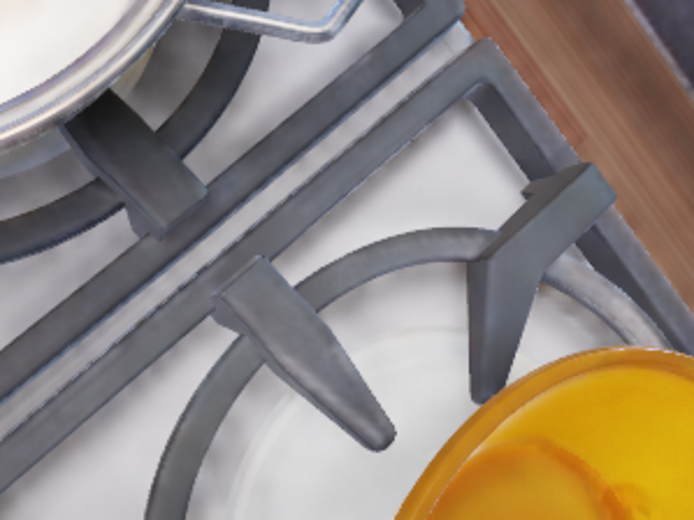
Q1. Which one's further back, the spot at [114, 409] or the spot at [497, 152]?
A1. the spot at [497, 152]

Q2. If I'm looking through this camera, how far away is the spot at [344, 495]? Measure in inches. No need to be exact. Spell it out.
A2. five inches

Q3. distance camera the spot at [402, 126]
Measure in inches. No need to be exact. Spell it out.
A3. six inches

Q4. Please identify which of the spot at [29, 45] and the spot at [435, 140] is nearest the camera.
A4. the spot at [29, 45]

